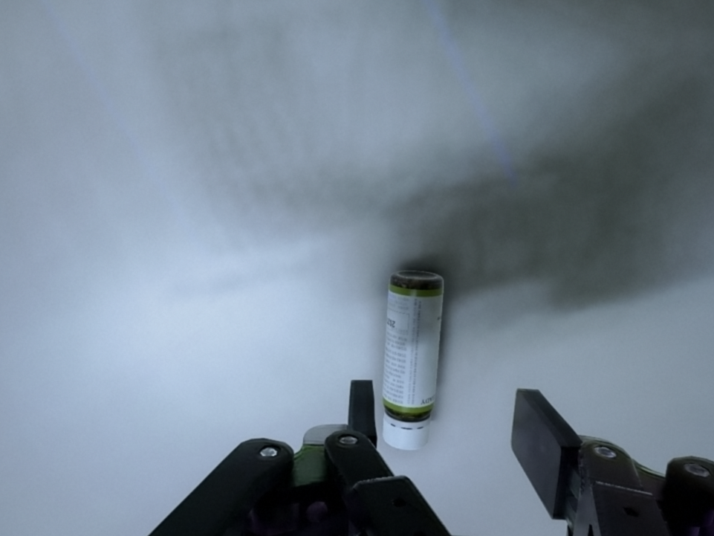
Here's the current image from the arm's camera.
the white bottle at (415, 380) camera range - 216 millimetres.
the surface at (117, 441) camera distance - 246 millimetres.
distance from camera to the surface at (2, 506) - 252 millimetres.
